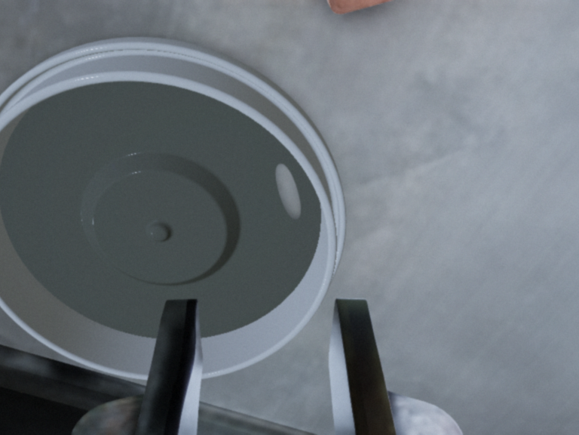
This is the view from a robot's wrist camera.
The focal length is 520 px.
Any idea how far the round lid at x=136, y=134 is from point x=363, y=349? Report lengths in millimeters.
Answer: 83 millimeters
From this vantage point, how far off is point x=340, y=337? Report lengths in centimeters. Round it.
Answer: 11 centimeters
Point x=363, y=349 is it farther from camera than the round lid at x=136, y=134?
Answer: No
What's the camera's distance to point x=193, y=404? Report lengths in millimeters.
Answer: 108 millimeters
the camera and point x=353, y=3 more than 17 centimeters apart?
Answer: No
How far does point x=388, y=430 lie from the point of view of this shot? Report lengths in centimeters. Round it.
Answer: 9 centimeters
